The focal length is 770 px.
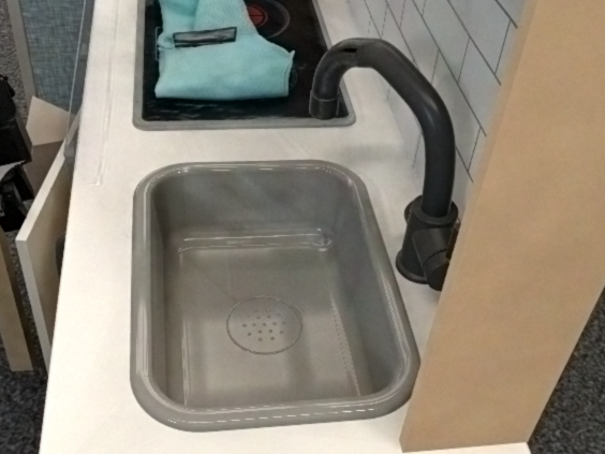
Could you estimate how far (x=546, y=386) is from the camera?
1.372 ft

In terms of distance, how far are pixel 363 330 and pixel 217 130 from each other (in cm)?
21.9

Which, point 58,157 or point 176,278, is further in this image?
point 58,157

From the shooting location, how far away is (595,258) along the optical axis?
35.0cm

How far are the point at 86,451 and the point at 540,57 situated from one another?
31.8 cm

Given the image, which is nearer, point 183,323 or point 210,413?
point 210,413

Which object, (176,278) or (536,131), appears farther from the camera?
(176,278)

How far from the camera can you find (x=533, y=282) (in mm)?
356

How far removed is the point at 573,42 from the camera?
0.27 meters

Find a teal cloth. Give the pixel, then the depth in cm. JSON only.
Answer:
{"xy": [233, 62], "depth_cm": 68.1}

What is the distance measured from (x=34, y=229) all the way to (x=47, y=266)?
6.0 centimetres

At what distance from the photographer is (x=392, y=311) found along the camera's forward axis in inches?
20.33

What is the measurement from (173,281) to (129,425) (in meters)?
0.18

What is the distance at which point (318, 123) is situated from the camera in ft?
2.21

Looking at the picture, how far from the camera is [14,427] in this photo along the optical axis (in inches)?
40.58

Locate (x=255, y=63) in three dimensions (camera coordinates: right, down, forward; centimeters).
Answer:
(-4.1, -14.3, 67.8)

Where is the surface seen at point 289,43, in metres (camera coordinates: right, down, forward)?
(-0.013, -0.184, 0.772)

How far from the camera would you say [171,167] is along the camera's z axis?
610 mm
